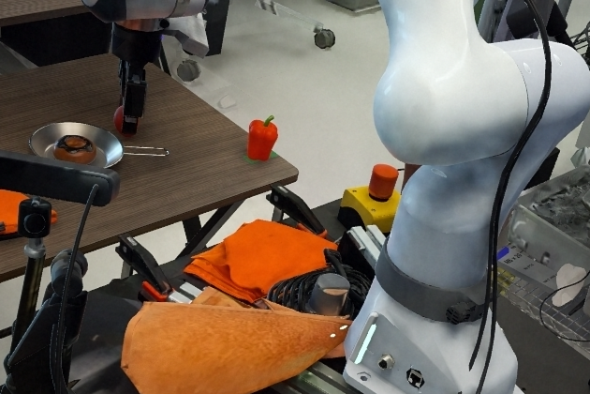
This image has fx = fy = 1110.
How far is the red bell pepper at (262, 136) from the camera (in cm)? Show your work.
True span ≈ 6.2 cm
Endpoints: (261, 160), (264, 122)
Span in pixels = √((264 - 261)² + (160 - 122)²) = 38 px
Depth = focal length × true span / span in pixels = 1110 × 6.2 / 38 = 181.1 cm
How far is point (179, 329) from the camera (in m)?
1.22
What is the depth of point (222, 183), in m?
1.70
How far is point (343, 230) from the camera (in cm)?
158.9
